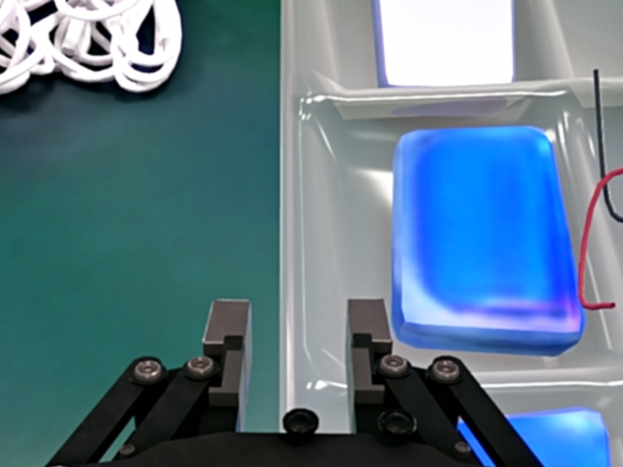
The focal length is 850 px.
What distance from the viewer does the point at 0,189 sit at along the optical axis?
28.9 centimetres

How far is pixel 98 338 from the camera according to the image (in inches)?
10.30

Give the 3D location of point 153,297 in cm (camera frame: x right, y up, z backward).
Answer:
(-5.0, -2.0, -26.8)

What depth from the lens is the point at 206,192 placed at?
0.29 m

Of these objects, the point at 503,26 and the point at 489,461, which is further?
the point at 503,26

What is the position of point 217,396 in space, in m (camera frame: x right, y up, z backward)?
(-0.017, -0.030, -0.155)

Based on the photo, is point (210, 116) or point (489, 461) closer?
point (489, 461)

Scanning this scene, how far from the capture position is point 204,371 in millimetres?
159

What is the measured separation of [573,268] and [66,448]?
0.536ft

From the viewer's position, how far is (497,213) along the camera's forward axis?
0.26 m

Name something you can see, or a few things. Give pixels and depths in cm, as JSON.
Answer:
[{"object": "blue battery pack", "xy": [507, 213], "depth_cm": 25.7}]

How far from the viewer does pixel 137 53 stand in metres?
0.29

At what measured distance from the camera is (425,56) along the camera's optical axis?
288 mm

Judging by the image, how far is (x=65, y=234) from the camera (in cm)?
28.0

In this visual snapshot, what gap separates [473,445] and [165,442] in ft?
0.36

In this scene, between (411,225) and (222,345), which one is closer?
(222,345)

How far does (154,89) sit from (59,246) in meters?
0.07
